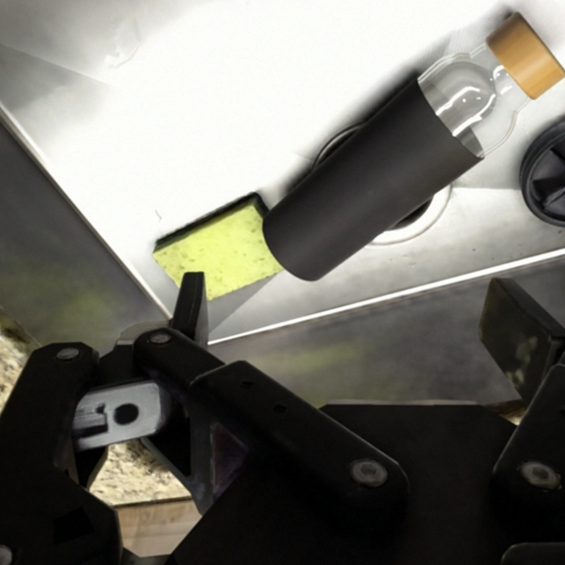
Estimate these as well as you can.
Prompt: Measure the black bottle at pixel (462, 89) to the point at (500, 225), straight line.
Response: 15.8 cm

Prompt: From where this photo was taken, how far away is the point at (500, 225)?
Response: 43.9 cm

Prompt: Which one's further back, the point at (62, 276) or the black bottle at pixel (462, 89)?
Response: the point at (62, 276)

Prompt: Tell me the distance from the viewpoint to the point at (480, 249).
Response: 45.5 cm

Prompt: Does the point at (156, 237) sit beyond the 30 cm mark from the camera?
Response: yes

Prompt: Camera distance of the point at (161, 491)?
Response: 49.4 cm

